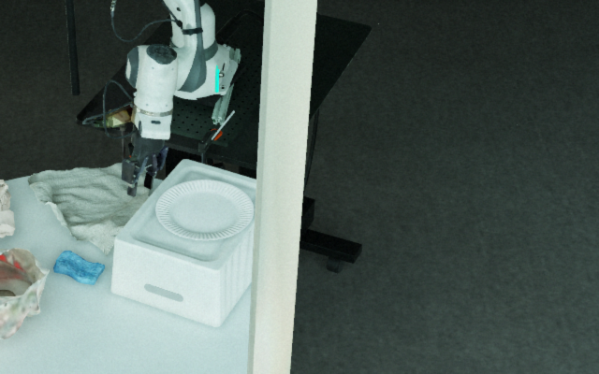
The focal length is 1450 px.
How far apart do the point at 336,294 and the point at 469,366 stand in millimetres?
494

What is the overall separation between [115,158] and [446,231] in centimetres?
118.5

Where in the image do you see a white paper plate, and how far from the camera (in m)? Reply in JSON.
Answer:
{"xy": [189, 217], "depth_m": 3.362}

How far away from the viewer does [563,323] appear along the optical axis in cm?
449.3

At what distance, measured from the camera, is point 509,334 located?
4.44 meters

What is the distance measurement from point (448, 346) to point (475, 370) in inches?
4.90

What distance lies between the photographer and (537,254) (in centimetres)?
475.8

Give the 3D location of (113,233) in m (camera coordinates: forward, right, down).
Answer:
(3.476, -0.446, 0.111)

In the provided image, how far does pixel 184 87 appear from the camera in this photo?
3291 millimetres

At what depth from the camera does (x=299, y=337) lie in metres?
4.38

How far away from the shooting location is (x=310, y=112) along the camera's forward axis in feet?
12.51

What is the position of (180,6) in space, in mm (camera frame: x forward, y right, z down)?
(3279, -270, -410)

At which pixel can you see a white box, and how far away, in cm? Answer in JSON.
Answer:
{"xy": [179, 286], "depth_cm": 327.6}

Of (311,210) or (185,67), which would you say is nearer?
(185,67)

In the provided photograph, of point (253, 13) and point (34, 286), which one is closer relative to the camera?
point (34, 286)

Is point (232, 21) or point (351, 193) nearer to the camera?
point (232, 21)

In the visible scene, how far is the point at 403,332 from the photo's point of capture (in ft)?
14.52

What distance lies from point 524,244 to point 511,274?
168mm

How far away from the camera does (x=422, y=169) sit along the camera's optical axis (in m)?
5.10
